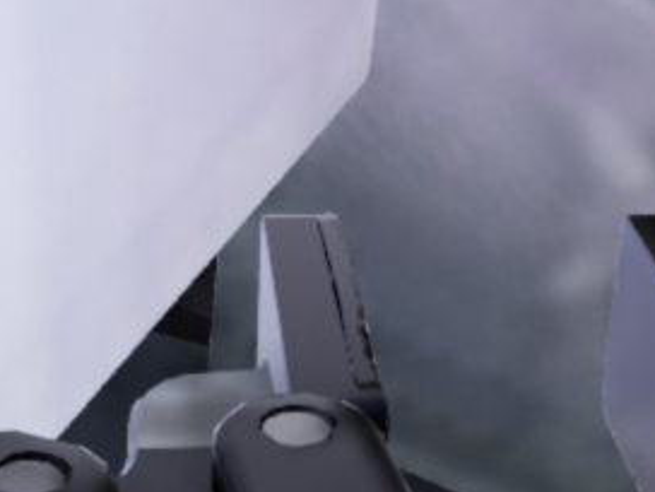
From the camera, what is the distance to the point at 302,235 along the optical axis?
0.160 m

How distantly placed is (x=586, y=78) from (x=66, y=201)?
0.339 metres

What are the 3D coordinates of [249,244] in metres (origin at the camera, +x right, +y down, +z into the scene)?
(-0.037, -0.001, 0.870)

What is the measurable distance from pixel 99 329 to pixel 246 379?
0.353m

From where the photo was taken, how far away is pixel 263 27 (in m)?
0.518

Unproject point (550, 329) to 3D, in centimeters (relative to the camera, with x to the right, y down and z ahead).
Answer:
(9.8, 3.7, 81.6)

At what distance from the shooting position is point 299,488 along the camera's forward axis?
4.61 inches

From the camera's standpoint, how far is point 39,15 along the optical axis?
0.393 metres

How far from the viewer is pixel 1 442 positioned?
0.120 metres

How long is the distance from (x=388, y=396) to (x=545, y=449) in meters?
0.080

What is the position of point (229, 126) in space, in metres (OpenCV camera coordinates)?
(-0.028, -0.034, 0.522)

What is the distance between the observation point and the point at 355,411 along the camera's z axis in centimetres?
12.7

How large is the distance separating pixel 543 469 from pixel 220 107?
1.344ft

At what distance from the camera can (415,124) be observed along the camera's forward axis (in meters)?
0.783

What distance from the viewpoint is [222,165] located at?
0.528 metres

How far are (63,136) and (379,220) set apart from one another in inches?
16.05

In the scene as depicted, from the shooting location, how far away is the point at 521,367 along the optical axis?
0.838 metres
